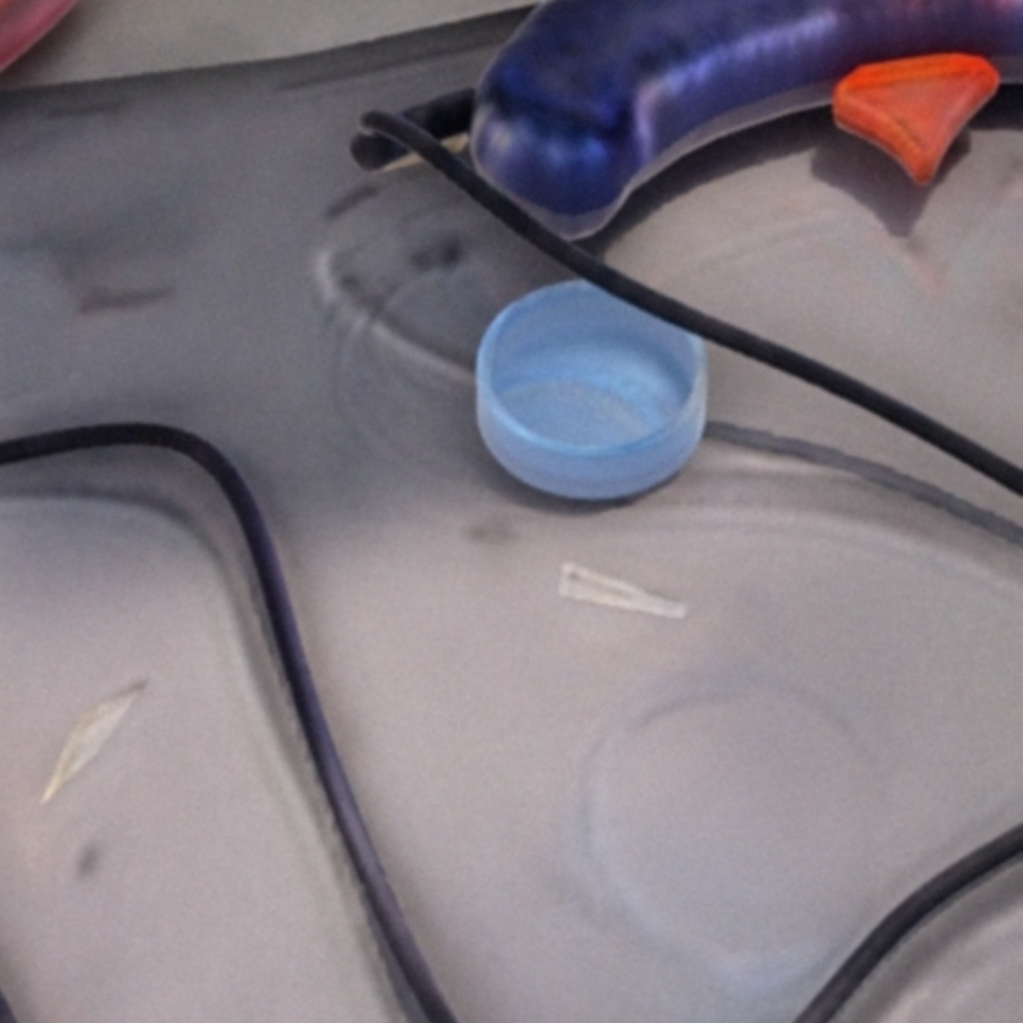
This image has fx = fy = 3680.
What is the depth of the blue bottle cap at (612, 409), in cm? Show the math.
Real span ≈ 3.3 cm
Edges: (482, 344), (693, 450)
Span in the image = sqrt((693 - 482)^2 + (450 - 344)^2) = 236 px
Depth = focal length * real span / span in the image = 3680 * 3.3 / 236 = 51.5 cm
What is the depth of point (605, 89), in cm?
52.9
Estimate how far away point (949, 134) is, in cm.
53.8
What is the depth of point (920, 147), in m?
0.534
